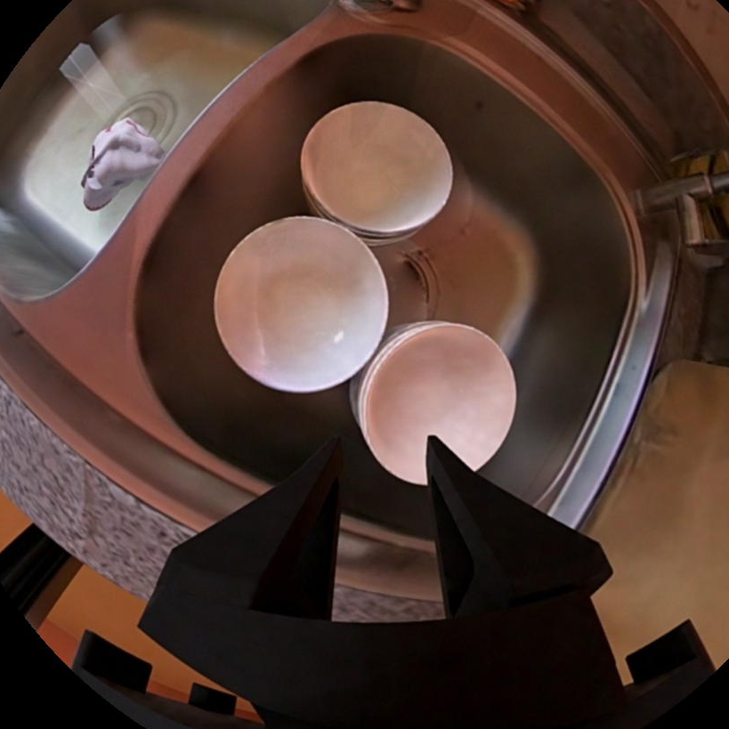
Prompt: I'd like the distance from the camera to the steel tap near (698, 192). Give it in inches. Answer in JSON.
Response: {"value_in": 4.9}

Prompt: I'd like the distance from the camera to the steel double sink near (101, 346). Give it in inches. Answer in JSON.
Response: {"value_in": 5.6}

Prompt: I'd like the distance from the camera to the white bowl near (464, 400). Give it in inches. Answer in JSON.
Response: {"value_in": 10.2}

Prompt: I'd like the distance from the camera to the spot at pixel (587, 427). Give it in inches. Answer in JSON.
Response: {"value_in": 8.3}

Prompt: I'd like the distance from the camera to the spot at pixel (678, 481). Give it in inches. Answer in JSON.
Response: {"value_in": 5.5}

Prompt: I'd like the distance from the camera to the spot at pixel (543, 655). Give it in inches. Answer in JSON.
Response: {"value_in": 1.0}

